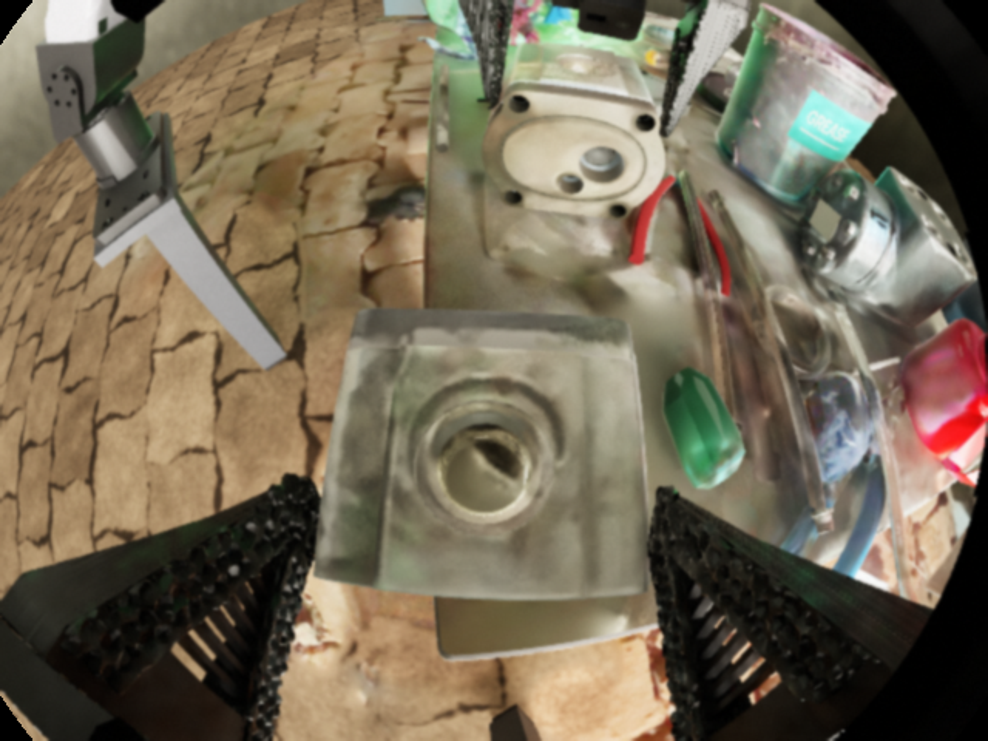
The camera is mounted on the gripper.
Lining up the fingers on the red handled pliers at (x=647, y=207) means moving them 9.6 centimetres to the right and 7.1 centimetres up.
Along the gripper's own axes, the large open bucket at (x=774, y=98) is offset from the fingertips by 21.1 centimetres to the right, 17.5 centimetres up and 20.1 centimetres forward.
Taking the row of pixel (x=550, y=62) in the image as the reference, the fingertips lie below it.
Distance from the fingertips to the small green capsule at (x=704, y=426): 10.6 centimetres.
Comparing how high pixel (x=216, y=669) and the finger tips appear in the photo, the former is lower.
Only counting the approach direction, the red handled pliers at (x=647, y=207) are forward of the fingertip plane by 17.7 centimetres.
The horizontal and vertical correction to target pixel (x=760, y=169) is 22.1 centimetres to the right and 11.8 centimetres up.
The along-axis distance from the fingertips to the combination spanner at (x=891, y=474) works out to 3.7 centimetres.
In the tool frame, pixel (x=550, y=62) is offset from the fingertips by 3.1 centimetres to the right, 15.2 centimetres up and 15.4 centimetres forward.
